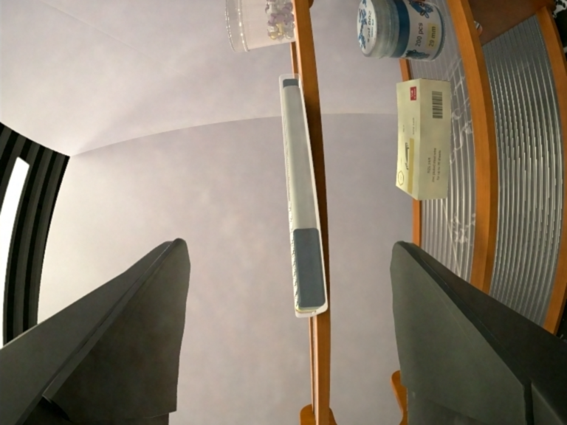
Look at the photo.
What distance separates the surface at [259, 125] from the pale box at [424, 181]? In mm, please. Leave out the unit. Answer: 443
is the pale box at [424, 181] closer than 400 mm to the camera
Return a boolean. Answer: True
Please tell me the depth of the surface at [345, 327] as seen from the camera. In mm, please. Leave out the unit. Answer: 436
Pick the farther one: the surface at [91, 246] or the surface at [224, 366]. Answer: surface at [91, 246]
